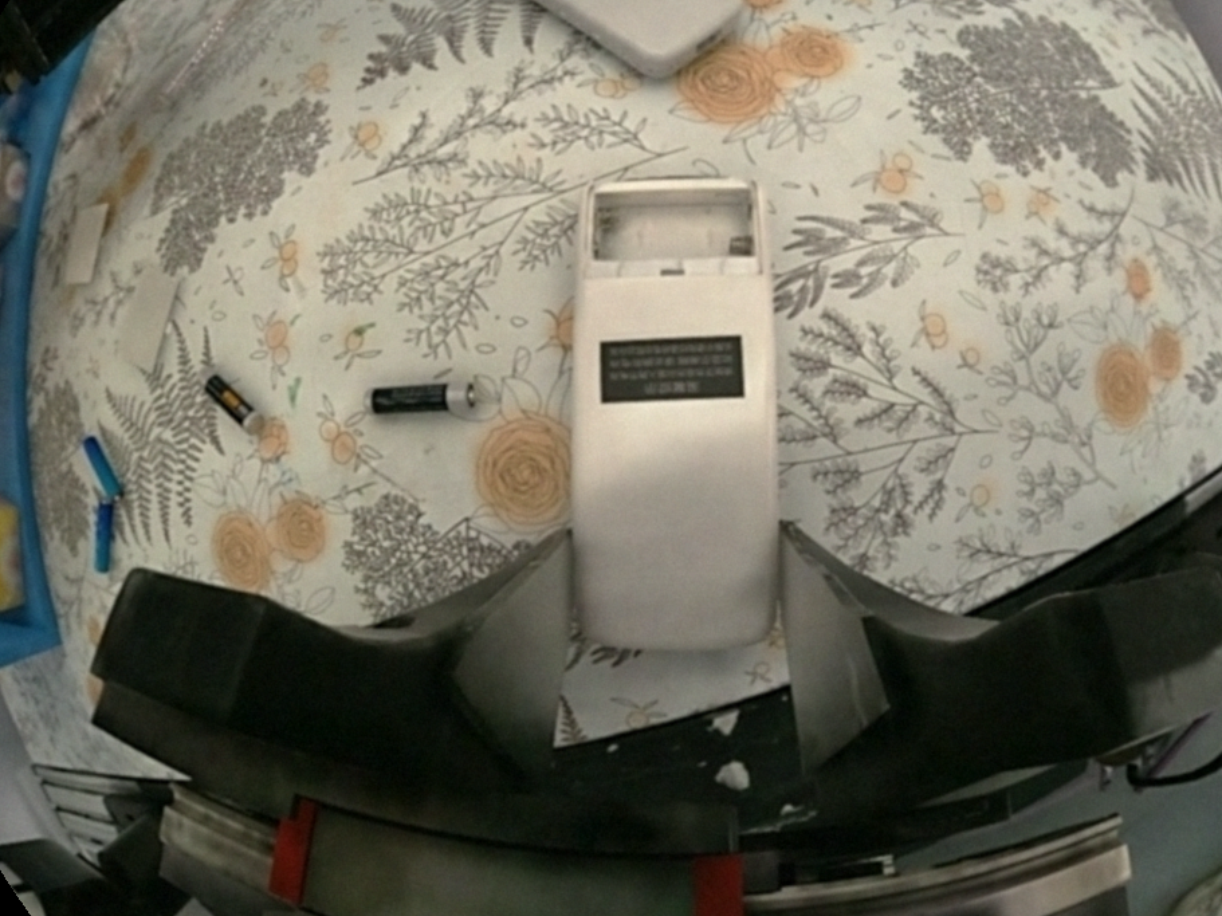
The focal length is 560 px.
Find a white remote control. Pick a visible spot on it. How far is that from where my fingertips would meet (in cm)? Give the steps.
Where the fingertips would meet: at (675, 516), depth ~ 14.4 cm
White remote control: at (639, 377), depth ~ 14.2 cm
Ahead = object depth - fingertip depth = 14.2 - 14.4 = -0.2 cm
Right of the fingertips ~ -0.9 cm
Down from the fingertips ~ -3.6 cm
Distance = sqrt(ahead**2 + right**2 + down**2) = sqrt((-0.2)**2 + (-0.9)**2 + (-3.6)**2) = 3.7 cm
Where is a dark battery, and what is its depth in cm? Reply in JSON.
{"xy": [441, 396], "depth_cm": 18.0}
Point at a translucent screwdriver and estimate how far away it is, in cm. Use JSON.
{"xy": [175, 91], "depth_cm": 17.2}
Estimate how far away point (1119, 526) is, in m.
0.201
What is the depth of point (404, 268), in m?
0.188
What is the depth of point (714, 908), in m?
0.023
